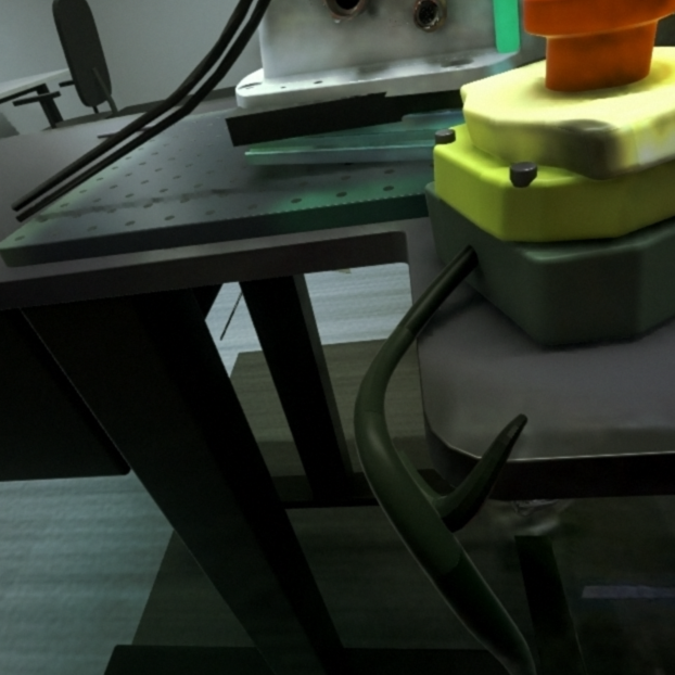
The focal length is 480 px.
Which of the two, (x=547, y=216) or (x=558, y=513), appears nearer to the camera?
(x=547, y=216)

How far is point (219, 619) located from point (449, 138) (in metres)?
1.024

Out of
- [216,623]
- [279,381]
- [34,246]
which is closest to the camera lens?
[34,246]

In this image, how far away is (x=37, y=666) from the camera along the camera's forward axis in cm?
92.5

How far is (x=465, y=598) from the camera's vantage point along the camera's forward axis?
12.4 cm

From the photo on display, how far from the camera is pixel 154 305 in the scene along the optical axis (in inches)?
12.01

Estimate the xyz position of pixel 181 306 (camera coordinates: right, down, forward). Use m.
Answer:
(-0.111, -0.022, 0.341)

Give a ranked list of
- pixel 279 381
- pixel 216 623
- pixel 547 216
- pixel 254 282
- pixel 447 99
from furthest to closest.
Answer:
pixel 216 623, pixel 279 381, pixel 254 282, pixel 447 99, pixel 547 216

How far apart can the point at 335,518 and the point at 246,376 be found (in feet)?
1.985

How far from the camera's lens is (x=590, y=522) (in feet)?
3.143

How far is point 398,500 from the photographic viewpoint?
0.119m

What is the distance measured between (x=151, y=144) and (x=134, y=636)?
94.3 cm

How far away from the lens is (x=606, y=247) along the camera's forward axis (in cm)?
13.6

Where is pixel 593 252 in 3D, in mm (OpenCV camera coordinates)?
(73, -24, 136)

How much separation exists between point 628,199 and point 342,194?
15.3 cm

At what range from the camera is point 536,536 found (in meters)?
0.856

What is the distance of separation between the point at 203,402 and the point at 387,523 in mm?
790

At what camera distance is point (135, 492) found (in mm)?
1226

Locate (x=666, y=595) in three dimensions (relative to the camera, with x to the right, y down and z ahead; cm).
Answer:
(57.6, 45.1, 83.3)

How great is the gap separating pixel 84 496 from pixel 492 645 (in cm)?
135.5

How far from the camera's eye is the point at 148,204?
30.2 cm

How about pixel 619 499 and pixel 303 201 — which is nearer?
pixel 303 201

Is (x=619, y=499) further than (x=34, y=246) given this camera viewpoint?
Yes
